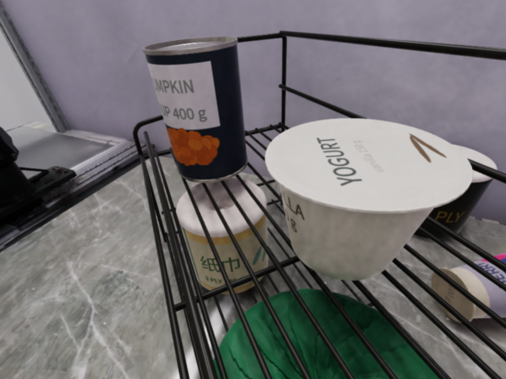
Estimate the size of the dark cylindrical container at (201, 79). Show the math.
Real span ≈ 13.0 cm
Opposite edges: (189, 38), (201, 182)
Apparent span = √((201 − 189)² + (182 − 38)²) = 144 px
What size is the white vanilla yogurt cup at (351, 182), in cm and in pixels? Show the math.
Real span ≈ 9.6 cm
Opposite edges: (290, 241), (409, 126)
Apparent span = √((409 − 290)² + (241 − 126)²) = 165 px
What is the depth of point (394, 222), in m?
0.105
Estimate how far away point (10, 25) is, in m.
0.604
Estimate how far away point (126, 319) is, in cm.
28.6
